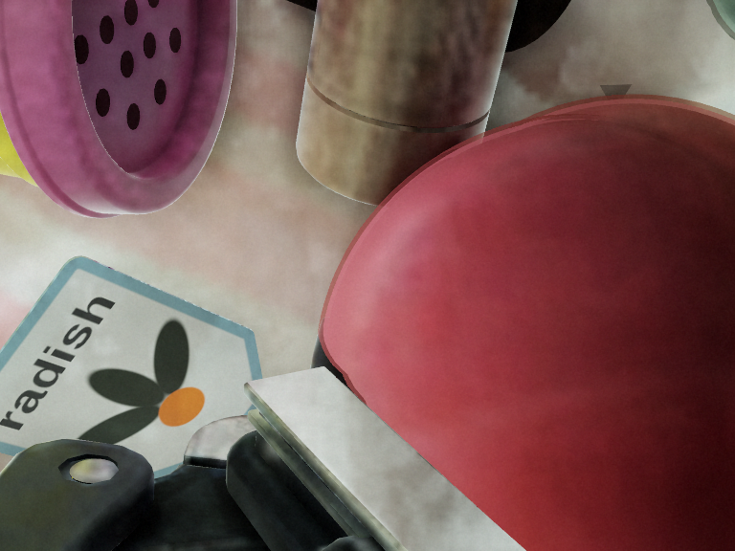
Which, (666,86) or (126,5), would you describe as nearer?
(126,5)

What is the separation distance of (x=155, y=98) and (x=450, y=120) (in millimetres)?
39

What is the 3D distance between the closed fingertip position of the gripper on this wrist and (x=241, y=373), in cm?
5.1

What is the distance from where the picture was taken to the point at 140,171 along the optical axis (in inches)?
5.96

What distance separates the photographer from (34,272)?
0.203 meters

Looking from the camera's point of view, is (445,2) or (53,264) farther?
(53,264)

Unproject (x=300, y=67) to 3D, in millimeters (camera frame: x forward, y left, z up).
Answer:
(177, 10, 31)

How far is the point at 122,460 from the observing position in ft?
0.374

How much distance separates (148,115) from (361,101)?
28mm

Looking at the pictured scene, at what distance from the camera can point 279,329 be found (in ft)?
0.666

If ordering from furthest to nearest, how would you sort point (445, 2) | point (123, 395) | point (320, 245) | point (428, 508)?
point (320, 245), point (123, 395), point (445, 2), point (428, 508)

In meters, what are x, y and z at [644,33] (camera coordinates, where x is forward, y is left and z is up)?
(0.167, -0.039, 0.034)

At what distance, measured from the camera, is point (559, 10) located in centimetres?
15.5

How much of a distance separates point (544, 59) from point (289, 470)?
85mm

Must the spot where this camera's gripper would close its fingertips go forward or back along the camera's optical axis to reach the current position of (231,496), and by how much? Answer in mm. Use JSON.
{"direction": "back", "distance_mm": 50}

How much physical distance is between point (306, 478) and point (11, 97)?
5.4 cm

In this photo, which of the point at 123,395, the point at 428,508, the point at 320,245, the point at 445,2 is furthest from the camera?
the point at 320,245

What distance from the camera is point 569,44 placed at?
170mm

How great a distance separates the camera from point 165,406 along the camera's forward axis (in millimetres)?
168

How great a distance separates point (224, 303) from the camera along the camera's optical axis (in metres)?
0.202

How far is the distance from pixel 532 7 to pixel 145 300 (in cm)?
6.4

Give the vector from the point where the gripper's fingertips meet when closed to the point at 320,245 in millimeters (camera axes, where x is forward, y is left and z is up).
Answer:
(23, 41, 20)

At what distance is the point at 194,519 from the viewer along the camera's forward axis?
115 millimetres

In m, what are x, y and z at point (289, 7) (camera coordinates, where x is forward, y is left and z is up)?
(0.172, 0.011, 0.039)

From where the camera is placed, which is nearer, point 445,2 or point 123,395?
point 445,2
